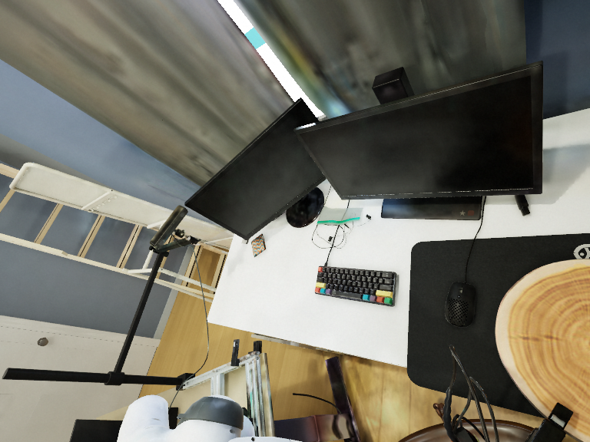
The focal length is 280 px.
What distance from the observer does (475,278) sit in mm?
744

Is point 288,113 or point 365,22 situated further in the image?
point 288,113

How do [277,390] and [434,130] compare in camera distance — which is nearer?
[434,130]

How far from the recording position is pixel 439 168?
729 mm

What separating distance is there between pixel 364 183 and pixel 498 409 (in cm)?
110.9

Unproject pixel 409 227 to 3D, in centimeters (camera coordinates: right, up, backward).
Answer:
(38.6, -2.2, -92.5)

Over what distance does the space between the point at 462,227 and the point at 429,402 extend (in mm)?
951

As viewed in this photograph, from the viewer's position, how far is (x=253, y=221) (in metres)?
1.186

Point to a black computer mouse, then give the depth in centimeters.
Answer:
[464,294], 71.8 centimeters

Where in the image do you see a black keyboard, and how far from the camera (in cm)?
(356, 288), 91.3 cm

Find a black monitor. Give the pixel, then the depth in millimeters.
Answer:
[498,135], 589 millimeters

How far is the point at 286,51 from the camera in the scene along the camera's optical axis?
0.734m

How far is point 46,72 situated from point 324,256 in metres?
1.247

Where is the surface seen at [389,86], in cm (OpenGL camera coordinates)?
(22.6, 32.4, -66.1)

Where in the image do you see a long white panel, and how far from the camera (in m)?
[63, 185], 1.169 m

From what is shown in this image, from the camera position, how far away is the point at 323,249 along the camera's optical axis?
1.106m

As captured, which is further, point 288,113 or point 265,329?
point 265,329

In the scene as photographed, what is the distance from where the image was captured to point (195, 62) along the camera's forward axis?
2.793ft

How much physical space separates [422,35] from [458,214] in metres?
0.499

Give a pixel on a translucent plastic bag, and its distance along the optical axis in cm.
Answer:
[326,213], 117.0 cm

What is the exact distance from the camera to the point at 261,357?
3.494ft

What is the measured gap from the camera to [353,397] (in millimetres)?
1485
